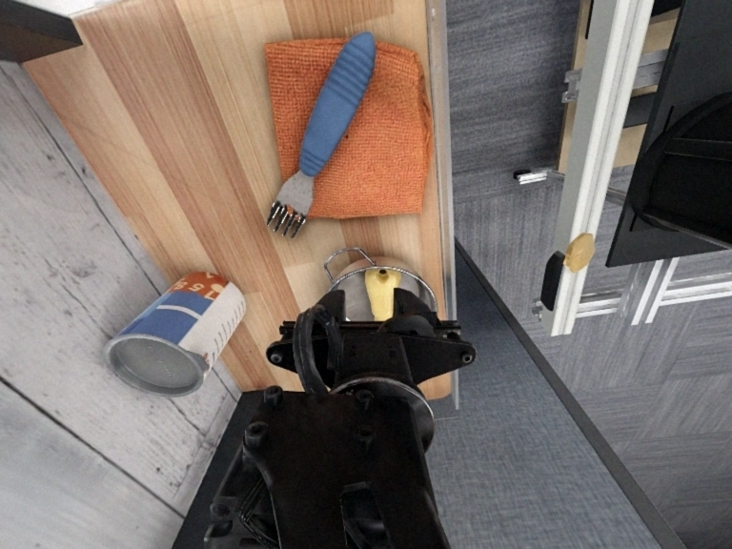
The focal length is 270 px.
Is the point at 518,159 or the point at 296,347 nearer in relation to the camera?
the point at 296,347

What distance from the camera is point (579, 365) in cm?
116.7

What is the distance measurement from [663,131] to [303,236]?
260 millimetres

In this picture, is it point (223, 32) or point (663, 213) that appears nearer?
point (223, 32)

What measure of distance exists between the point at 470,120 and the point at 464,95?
0.059 meters

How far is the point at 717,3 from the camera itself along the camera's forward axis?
0.150m

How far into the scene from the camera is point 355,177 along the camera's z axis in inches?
7.53

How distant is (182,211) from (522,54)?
0.811 m

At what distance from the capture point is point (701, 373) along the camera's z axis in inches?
46.88

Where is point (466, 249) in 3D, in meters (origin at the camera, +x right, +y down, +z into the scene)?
(0.331, -0.083, 0.886)

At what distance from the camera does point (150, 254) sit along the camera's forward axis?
229 millimetres

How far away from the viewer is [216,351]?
8.12 inches

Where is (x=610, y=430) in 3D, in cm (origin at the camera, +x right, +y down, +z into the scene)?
(128.8, 82.1, 141.7)

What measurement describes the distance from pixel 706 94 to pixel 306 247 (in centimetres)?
28.5

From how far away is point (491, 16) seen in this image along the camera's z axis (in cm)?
59.8

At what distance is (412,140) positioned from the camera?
180mm

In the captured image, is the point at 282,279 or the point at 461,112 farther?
the point at 461,112
